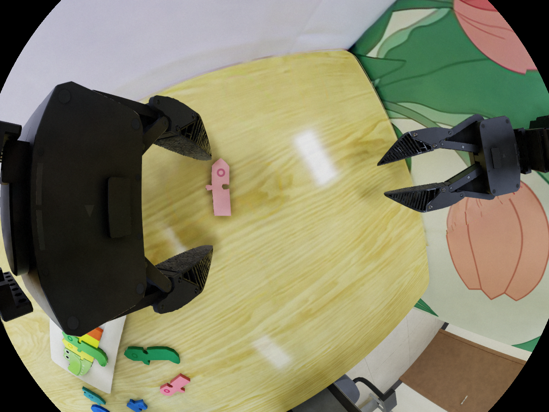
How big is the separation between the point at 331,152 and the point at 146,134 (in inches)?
10.14

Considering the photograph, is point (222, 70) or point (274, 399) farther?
point (274, 399)

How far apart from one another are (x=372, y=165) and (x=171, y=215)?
0.318 metres

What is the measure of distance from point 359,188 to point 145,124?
30.2cm

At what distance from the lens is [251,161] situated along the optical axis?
0.251 metres

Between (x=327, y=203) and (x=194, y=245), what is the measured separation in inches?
7.50

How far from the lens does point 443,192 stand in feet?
0.548

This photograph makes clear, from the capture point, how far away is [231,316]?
0.244 metres

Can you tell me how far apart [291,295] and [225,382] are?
0.633 feet

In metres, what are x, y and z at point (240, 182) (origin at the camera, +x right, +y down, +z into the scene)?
(-0.041, -0.029, 0.247)

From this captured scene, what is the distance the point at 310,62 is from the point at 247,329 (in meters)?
0.428

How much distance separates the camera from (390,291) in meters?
0.351

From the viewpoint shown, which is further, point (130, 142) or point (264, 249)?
point (264, 249)

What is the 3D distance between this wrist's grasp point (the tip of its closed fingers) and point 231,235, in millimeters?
60

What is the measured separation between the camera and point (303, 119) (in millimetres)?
275

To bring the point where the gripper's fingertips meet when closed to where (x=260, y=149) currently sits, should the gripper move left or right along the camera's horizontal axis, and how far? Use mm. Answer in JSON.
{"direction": "right", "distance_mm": 45}

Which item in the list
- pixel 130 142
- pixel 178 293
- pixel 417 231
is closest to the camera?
pixel 130 142

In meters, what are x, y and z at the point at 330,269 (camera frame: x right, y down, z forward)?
(0.085, 0.097, 0.294)

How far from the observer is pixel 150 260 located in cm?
21.0

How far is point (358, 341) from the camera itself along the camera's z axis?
0.327m

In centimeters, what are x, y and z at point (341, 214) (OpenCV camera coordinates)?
(10.2, 1.3, 29.9)

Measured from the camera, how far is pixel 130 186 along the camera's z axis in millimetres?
65

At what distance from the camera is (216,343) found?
0.774 feet

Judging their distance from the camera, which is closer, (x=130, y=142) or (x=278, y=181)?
(x=130, y=142)

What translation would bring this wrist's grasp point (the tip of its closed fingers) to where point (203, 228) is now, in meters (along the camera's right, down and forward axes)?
(-0.021, 0.030, 0.032)

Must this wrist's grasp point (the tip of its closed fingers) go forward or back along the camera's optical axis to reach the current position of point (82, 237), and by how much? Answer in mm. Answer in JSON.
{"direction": "back", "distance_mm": 158}

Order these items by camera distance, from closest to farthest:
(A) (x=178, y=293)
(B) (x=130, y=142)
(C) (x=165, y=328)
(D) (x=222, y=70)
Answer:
(B) (x=130, y=142), (A) (x=178, y=293), (C) (x=165, y=328), (D) (x=222, y=70)
